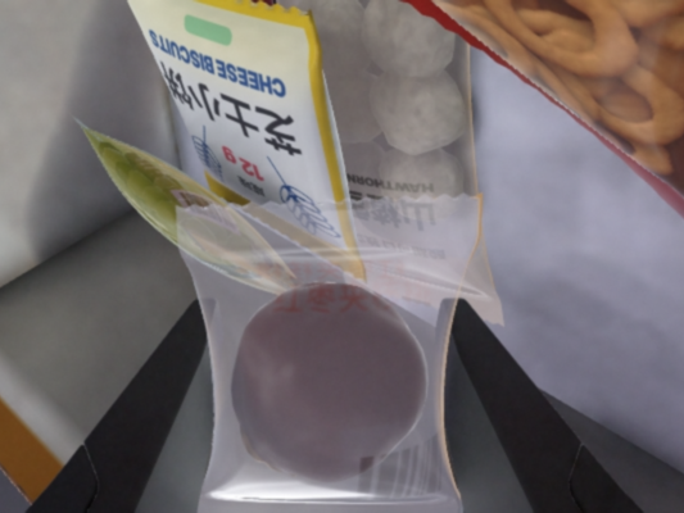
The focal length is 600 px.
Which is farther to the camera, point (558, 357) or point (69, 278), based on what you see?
point (69, 278)

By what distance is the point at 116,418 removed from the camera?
0.081 meters

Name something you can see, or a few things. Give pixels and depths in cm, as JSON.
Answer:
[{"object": "green raisin pack", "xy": [159, 196], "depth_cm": 12.7}]

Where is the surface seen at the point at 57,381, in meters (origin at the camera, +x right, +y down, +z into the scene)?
(-0.079, 0.035, 0.163)

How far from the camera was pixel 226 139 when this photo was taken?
5.71 inches

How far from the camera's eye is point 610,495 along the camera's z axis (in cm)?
7.4

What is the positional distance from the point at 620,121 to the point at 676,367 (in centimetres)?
9.4

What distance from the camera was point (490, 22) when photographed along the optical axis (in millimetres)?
65

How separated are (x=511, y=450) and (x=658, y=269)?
6.8cm

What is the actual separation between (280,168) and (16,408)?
0.318 feet

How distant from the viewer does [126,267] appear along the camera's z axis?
0.196 meters

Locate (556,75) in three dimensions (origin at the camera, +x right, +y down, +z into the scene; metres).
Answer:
(0.022, -0.019, 0.064)

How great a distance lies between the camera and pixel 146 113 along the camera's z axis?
20.4 cm

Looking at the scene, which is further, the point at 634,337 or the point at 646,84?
the point at 634,337

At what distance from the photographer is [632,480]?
149 mm

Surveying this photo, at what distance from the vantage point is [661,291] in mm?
128

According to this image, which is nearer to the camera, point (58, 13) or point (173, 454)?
point (173, 454)

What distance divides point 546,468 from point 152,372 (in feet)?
0.186
